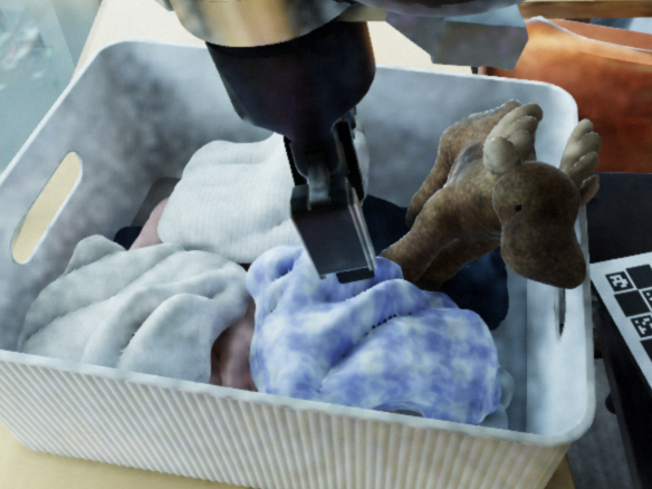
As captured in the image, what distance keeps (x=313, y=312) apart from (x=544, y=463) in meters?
0.164

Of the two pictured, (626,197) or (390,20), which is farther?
(626,197)

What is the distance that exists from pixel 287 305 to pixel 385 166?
20.7 cm

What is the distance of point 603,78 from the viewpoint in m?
0.758

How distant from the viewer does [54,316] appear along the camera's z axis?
479 millimetres

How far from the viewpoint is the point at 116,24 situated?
0.864 metres

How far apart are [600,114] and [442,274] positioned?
0.431m

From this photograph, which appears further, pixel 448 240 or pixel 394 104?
pixel 394 104

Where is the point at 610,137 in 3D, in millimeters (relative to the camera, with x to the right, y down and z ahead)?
(364, -136, 858)

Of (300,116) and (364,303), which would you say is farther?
(364,303)

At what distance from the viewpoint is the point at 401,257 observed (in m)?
0.499

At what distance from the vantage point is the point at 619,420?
512 millimetres

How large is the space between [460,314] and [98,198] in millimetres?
311

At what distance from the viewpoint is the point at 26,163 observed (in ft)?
1.611

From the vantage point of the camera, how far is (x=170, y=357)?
0.416 m

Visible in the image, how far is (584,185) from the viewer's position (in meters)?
0.408

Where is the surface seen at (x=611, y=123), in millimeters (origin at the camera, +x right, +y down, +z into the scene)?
(353, -149, 829)

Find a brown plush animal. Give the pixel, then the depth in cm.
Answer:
[539, 202], 38.8 cm
